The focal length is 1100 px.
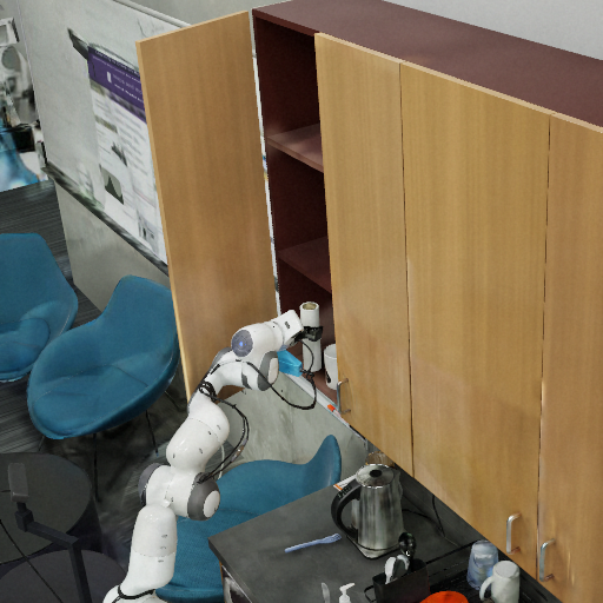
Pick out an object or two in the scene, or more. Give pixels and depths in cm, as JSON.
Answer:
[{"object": "silver electric kettle", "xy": [385, 516], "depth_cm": 321.9}, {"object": "cabinet door", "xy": [498, 333], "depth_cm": 225.4}]

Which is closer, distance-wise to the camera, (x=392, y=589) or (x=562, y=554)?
(x=562, y=554)

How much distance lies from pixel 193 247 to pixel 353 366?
1.719ft

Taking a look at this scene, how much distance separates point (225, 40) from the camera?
2.77 meters

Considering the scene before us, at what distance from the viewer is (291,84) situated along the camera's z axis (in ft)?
9.65

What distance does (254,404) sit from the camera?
16.060 feet

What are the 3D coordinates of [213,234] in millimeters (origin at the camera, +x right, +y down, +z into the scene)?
(-234, -177, 2939)

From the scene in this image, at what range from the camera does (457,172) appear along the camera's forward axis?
7.256 feet

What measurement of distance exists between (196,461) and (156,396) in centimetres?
222.3

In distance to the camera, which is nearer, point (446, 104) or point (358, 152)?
point (446, 104)

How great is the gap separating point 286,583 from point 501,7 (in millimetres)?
1724

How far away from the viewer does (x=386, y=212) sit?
2494 millimetres

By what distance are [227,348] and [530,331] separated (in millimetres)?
1057

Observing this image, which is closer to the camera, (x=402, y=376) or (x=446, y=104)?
(x=446, y=104)

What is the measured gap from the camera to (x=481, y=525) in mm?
2546

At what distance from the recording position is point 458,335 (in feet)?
7.83

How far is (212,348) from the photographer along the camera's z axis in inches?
120.46

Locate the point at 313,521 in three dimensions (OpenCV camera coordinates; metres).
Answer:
(0.039, 0.684, 3.435)
